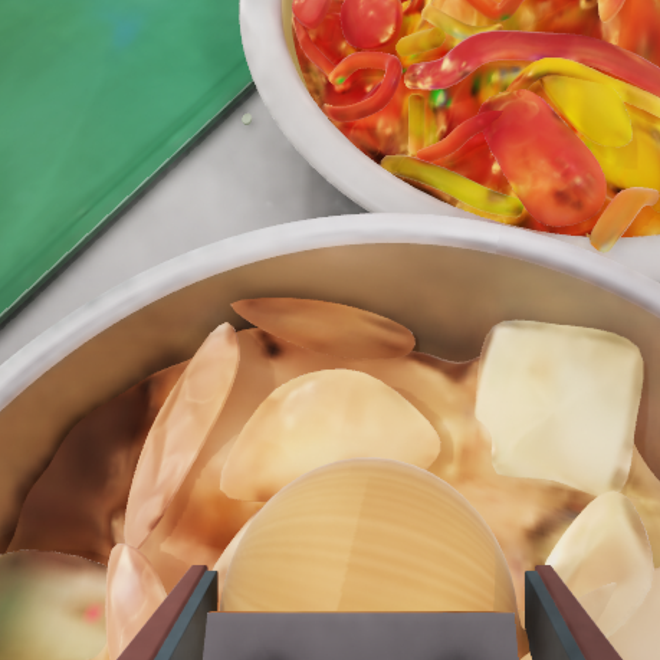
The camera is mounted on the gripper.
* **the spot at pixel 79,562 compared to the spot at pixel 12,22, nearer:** The spot at pixel 79,562
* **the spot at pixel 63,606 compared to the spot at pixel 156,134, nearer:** The spot at pixel 63,606
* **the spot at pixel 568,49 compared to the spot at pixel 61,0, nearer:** The spot at pixel 568,49
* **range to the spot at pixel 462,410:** 23.2 cm
